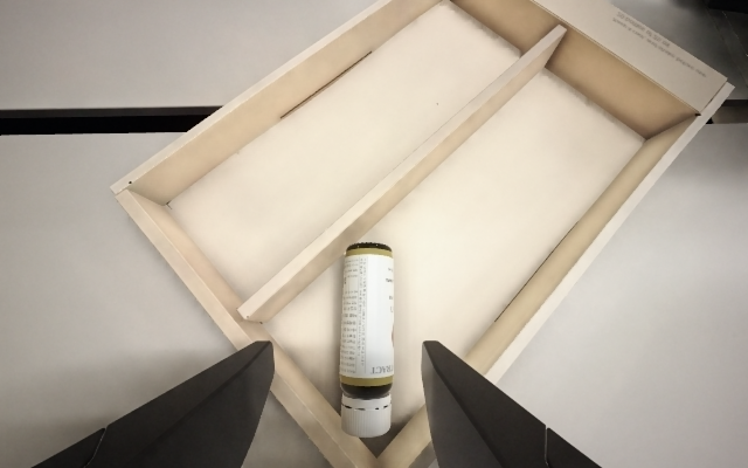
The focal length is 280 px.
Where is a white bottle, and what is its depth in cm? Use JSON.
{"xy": [362, 345], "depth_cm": 11.5}
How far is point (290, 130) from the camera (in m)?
0.171
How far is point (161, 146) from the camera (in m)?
0.168
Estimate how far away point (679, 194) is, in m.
0.170
